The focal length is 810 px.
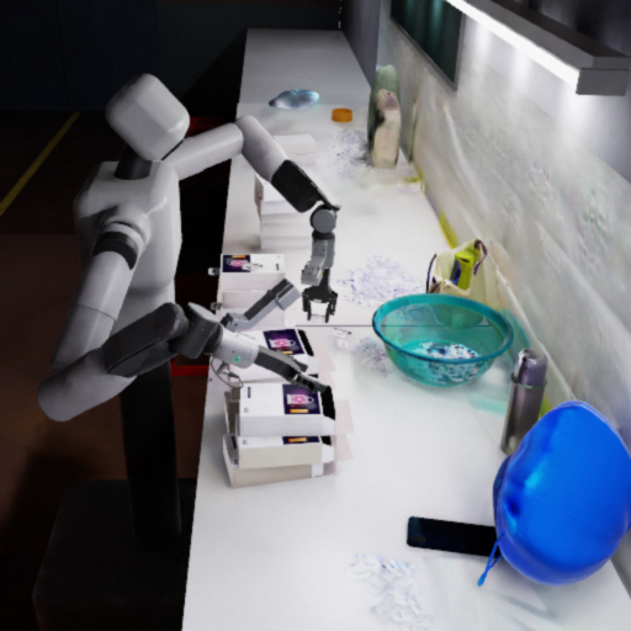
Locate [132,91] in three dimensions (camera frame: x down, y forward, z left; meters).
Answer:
(-0.442, 1.594, 0.361)

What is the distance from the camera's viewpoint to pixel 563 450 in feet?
4.30

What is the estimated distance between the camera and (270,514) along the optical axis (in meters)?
1.54

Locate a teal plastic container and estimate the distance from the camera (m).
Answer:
[429, 322], 2.128 m

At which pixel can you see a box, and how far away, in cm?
(313, 449), 157.6 cm

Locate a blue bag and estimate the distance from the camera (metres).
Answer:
[578,526], 1.266 metres

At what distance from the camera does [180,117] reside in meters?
1.65

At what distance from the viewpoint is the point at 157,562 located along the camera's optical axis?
2104 millimetres

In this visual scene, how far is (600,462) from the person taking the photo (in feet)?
4.28

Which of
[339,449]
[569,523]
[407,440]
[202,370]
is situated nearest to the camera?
[569,523]

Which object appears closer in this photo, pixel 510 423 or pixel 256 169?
pixel 510 423

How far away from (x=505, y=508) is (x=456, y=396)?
0.65 m

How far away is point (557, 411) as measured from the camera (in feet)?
4.46

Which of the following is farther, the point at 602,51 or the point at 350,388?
the point at 350,388

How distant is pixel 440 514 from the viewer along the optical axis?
1551mm

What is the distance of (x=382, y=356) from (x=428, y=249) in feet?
2.42

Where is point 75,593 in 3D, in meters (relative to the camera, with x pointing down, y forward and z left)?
(0.690, 2.006, 0.595)

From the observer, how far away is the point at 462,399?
6.228 feet

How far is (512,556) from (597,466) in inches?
7.88

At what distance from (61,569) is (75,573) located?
0.04 metres
